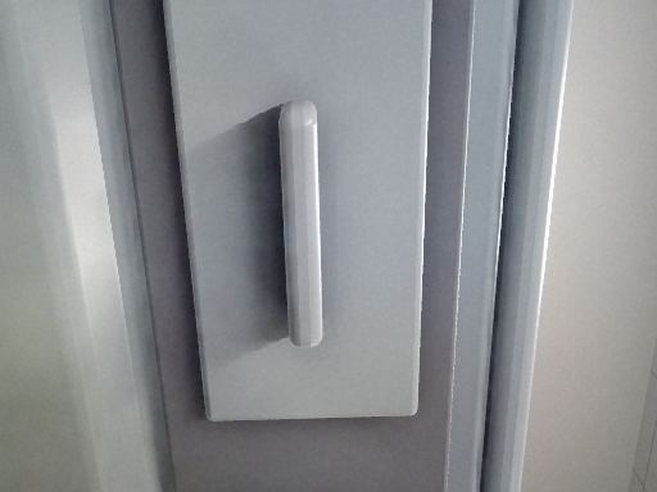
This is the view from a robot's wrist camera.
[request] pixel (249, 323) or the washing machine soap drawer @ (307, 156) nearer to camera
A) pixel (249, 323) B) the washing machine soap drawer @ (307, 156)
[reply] B
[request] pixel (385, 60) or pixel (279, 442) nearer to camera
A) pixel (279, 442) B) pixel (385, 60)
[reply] B
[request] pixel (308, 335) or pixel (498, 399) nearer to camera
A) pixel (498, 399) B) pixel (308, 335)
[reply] B
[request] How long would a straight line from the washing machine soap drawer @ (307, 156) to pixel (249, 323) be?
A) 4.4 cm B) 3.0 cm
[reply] A
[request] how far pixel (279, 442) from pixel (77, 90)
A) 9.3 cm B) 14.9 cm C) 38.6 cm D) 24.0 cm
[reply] A
